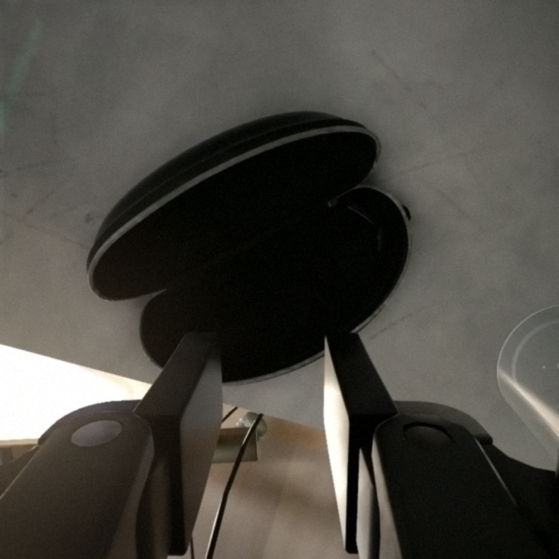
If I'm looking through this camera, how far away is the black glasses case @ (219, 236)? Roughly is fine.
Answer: 23 cm.
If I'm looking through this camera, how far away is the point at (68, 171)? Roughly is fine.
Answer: 24 cm.
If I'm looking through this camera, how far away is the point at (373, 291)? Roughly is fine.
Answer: 23 cm.
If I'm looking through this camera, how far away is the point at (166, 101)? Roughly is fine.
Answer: 23 cm.
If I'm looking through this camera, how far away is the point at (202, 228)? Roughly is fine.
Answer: 23 cm.
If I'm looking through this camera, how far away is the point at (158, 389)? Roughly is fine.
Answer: 6 cm.
